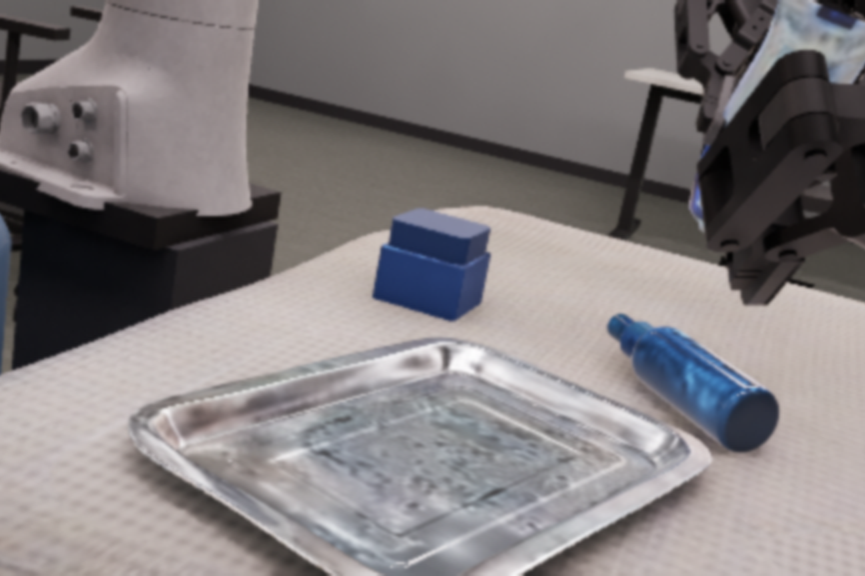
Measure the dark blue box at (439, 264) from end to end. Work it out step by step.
Actual size: about 8.1 cm
Endpoints: (380, 249), (486, 277)
Size in the image = sqrt((486 - 380)^2 + (277 - 249)^2) = 110 px
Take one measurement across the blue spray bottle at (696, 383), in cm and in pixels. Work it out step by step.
Actual size: about 4.0 cm
Endpoints: (678, 411), (716, 355)
Size in the image = sqrt((716 - 678)^2 + (411 - 355)^2) = 68 px
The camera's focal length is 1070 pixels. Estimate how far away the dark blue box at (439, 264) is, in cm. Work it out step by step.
Distance = focal length * actual size / size in the image = 1070 * 8.1 / 110 = 78.8 cm
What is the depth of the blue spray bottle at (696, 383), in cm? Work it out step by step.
Distance = focal length * actual size / size in the image = 1070 * 4.0 / 68 = 62.9 cm
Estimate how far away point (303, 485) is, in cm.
46.1
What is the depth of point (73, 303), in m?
0.816
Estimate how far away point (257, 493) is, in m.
0.447
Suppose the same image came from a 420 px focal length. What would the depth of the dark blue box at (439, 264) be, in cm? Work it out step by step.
Distance = focal length * actual size / size in the image = 420 * 8.1 / 110 = 30.9 cm
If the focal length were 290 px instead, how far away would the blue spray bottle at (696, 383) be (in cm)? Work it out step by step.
Distance = focal length * actual size / size in the image = 290 * 4.0 / 68 = 17.1 cm
